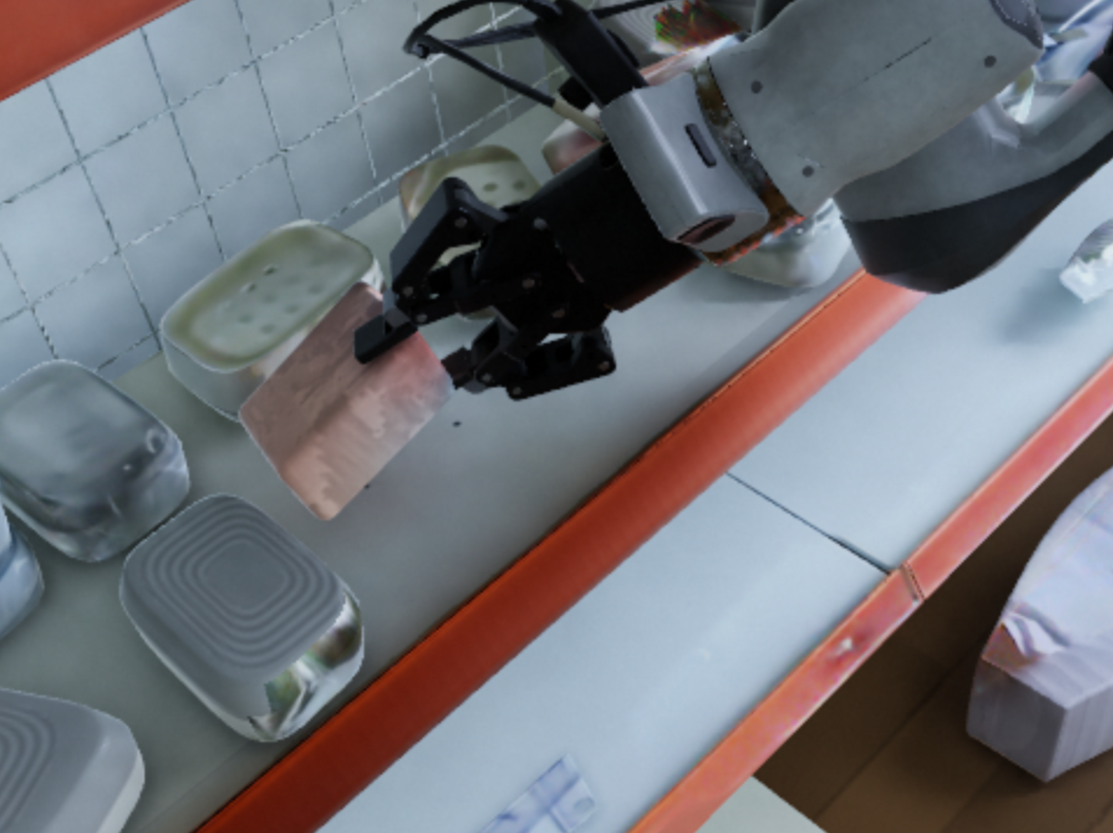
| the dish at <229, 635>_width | 9 centimeters. |
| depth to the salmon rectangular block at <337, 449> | 73 centimeters. |
